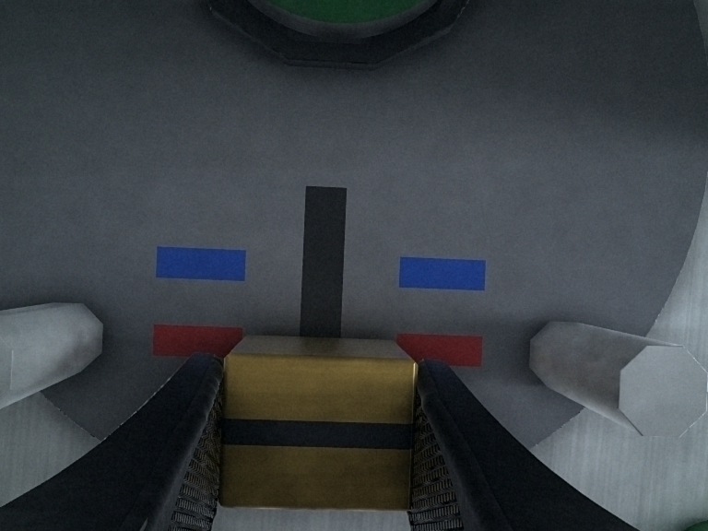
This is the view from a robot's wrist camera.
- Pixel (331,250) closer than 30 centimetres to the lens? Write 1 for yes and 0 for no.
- 1
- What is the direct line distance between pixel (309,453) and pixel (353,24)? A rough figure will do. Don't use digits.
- Seven centimetres.
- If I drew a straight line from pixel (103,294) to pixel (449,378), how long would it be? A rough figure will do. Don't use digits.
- Seven centimetres.
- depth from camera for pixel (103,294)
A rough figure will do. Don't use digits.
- Fourteen centimetres.
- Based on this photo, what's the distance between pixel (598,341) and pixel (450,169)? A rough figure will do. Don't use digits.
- Five centimetres.
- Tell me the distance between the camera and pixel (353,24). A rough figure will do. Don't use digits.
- Thirteen centimetres.
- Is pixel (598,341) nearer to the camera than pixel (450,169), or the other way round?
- Pixel (598,341).
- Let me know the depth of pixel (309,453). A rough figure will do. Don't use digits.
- Eleven centimetres.
